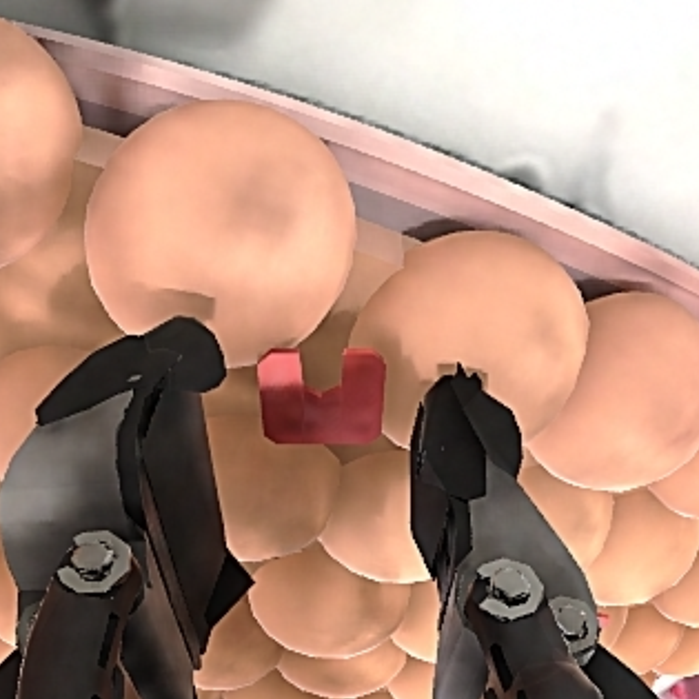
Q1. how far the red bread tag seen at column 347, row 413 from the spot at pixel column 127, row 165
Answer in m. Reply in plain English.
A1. Straight-line distance, the red bread tag seen at column 347, row 413 to the spot at pixel column 127, row 165: 0.061 m.

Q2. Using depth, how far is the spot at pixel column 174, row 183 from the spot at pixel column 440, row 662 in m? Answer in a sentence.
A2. Going straight from the spot at pixel column 174, row 183 to the spot at pixel column 440, row 662 covers 0.083 m.

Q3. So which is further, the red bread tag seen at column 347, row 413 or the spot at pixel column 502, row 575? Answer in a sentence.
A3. Of the two, the red bread tag seen at column 347, row 413 and the spot at pixel column 502, row 575, the farther is the red bread tag seen at column 347, row 413.

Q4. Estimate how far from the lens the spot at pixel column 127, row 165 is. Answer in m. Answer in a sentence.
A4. The spot at pixel column 127, row 165 has a depth from the camera of 0.107 m.

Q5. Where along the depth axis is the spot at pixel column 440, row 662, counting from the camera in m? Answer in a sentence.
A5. The spot at pixel column 440, row 662 sits 0.092 m from the camera.

